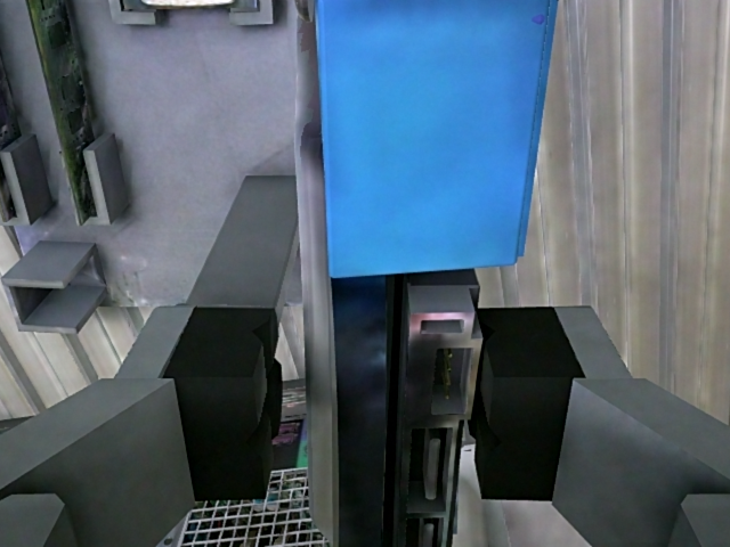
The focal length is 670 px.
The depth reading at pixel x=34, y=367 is 38 cm.
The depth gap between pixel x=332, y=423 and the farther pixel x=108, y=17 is 20 cm.
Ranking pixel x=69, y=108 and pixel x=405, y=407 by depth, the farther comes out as pixel x=69, y=108.
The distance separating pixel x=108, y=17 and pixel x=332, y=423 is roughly 26 cm.
